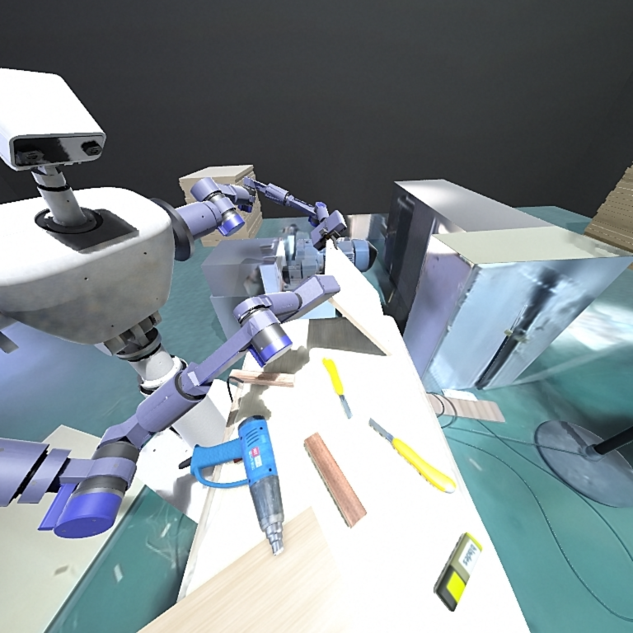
Between the brown wooden block at [259, 378] and the blue heat gun at [269, 499], the one that lies farther from the camera is the brown wooden block.
In this image, the depth of point [107, 305] is roughly 48.0 cm.
The scene depth at the yellow utility knife at [424, 470] is 52.0 cm.
The distance from the camera to the pale square wooden board at [356, 292] is 81.4 cm.
